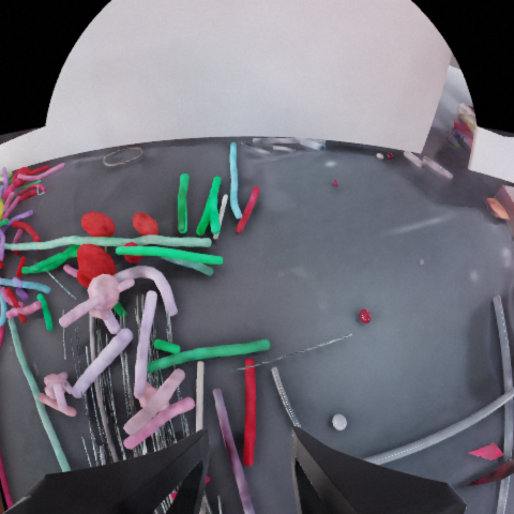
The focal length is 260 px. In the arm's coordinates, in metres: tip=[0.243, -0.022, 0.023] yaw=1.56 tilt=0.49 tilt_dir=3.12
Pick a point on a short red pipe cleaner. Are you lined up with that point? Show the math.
Short red pipe cleaner: pixel (252, 423)
Spot straight below the gripper: (252, 427)
Error right in the image ≈ -0.001 m
Error up in the image ≈ 0.002 m
Image right, in the arm's axes = (cos(yaw), sin(yaw)) = (cos(1.56), sin(1.56)) = (0.011, 1.000)
Image up, in the arm's axes = (-sin(yaw), cos(yaw)) = (-1.000, 0.011)
Move = error right * image right + error up * image up = -0.001 * (0.011, 1.000) + 0.002 * (-1.000, 0.011) = (-0.002, -0.001) m
Target = tip + move = (0.243, -0.022) + (-0.002, -0.001) = (0.241, -0.023) m
Length of the move = sqrt((-0.002)^2 + (-0.001)^2) = 0.002 m
Lined up (within 0.02 m)? 0.002 < 0.02, so yes
